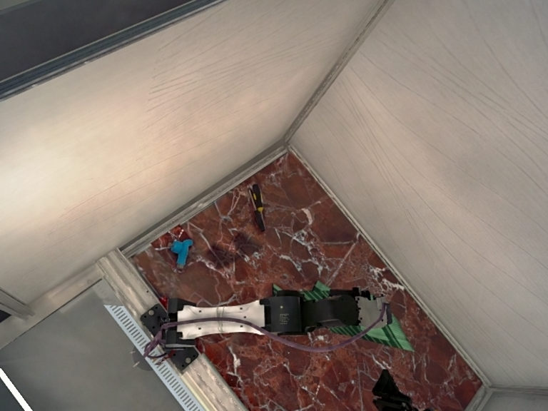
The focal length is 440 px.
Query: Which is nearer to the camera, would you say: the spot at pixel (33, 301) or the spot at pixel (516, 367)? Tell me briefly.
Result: Going with the spot at pixel (33, 301).
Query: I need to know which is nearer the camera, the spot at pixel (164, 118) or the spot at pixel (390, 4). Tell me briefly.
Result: That's the spot at pixel (164, 118).
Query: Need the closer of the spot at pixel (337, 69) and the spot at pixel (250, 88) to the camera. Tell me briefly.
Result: The spot at pixel (250, 88), by the look of it.
